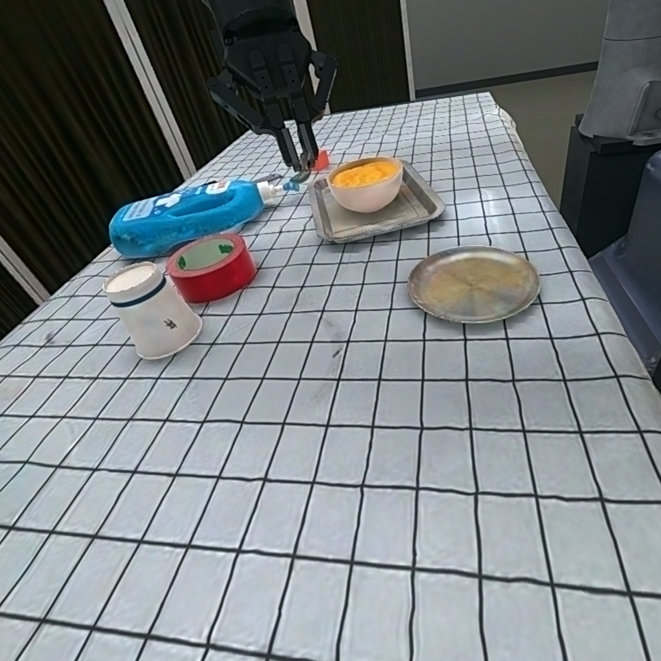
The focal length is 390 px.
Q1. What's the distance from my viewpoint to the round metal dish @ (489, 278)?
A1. From the viewpoint of this photo, the round metal dish @ (489, 278) is 40 cm away.

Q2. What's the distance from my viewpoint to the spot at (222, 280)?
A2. From the viewpoint of this photo, the spot at (222, 280) is 48 cm away.

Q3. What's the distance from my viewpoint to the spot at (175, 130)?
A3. From the viewpoint of this photo, the spot at (175, 130) is 109 cm away.

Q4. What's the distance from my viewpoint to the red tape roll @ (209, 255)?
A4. From the viewpoint of this photo, the red tape roll @ (209, 255) is 55 cm away.

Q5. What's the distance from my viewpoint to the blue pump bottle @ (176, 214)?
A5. From the viewpoint of this photo, the blue pump bottle @ (176, 214) is 61 cm away.

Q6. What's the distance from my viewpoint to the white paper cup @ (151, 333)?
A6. From the viewpoint of this photo, the white paper cup @ (151, 333) is 42 cm away.

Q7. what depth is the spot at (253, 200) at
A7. The distance between the lens and the spot at (253, 200) is 62 cm.

